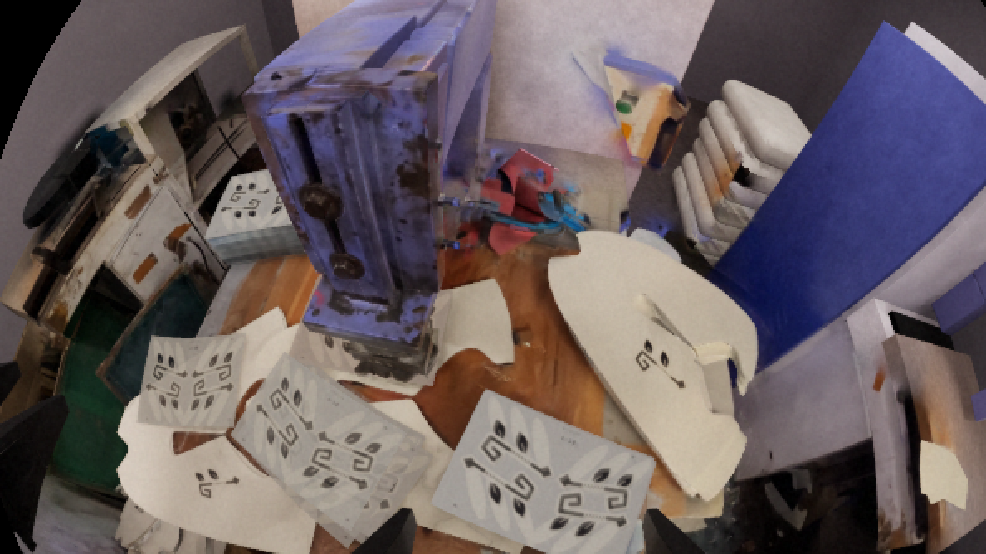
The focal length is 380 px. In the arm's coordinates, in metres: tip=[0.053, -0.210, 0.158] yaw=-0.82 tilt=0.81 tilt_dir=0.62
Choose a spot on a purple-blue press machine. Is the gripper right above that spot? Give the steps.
Purple-blue press machine: pixel (384, 92)
Going straight down, the gripper lands at: (497, 514)
Offset right in the image ≈ -0.085 m
Offset up in the image ≈ 0.196 m
Image right, in the arm's axes = (cos(yaw), sin(yaw)) = (cos(-0.82), sin(-0.82)) = (0.682, -0.731)
Image up, in the arm's axes = (-sin(yaw), cos(yaw)) = (0.731, 0.682)
Move = offset right * image right + offset up * image up = -0.085 * (0.682, -0.731) + 0.196 * (0.731, 0.682) = (0.085, 0.196) m
New position = tip + move = (0.053, -0.210) + (0.085, 0.196) = (0.138, -0.014) m
Length of the move = sqrt(0.085^2 + 0.196^2) = 0.214 m
Lined up (within 0.02 m)? 0.214 >= 0.02, so no
